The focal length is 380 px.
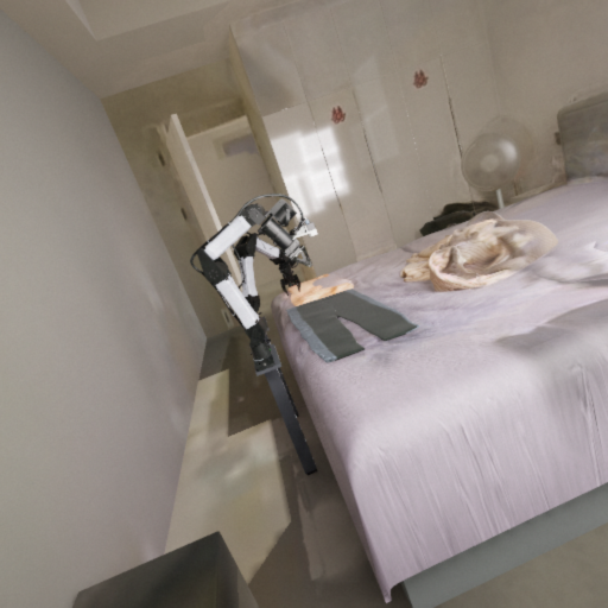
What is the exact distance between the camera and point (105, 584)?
3.077 ft

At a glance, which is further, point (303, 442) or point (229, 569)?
point (303, 442)

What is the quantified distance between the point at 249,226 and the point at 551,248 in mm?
1185

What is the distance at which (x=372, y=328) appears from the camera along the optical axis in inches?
53.66

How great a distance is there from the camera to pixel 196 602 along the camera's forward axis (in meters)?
0.811

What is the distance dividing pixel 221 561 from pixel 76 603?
0.359 m

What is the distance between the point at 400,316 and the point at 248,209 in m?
0.654

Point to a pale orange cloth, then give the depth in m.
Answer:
(308, 289), 2.337 m

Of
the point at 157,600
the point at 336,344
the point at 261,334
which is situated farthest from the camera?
the point at 261,334

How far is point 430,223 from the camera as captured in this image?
3.132 m

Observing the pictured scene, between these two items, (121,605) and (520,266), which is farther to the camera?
(520,266)

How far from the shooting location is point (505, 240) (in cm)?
154.3

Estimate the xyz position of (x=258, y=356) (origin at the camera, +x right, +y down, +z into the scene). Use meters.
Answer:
(-0.170, 0.197, 1.434)

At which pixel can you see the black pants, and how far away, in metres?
(321, 322), 1.618 metres

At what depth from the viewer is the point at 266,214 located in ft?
4.208

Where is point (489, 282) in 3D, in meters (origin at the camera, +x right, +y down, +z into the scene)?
(0.691, -0.082, 1.431)

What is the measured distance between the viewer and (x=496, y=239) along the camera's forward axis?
155.3cm

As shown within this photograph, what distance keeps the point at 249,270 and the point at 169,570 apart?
125.2 centimetres

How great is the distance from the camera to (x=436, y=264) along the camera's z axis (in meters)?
1.491
